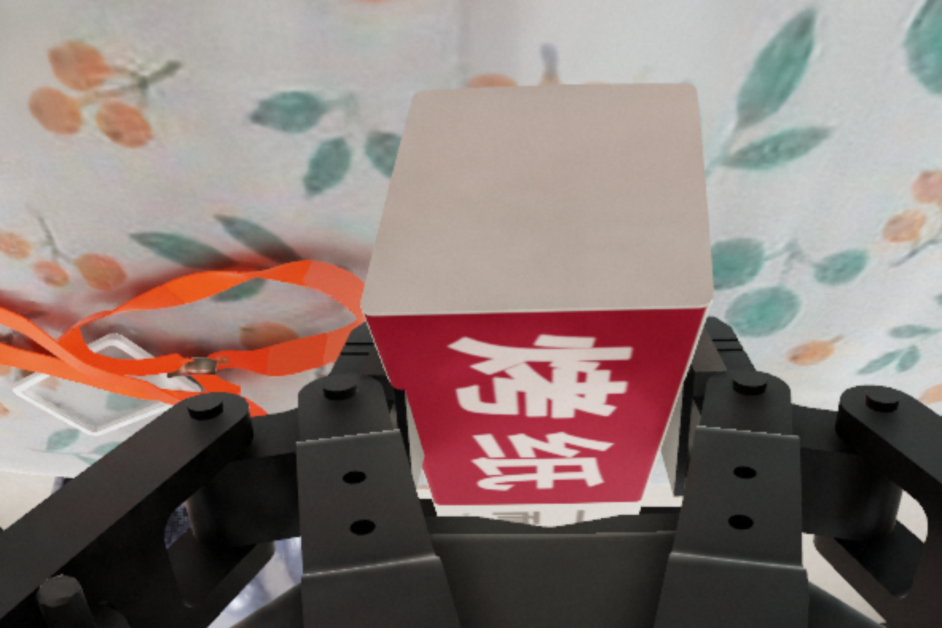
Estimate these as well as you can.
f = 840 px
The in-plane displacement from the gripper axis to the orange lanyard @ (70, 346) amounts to 198 mm to the left and 70 mm down.
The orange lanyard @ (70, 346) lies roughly 259 mm from the fingertips.
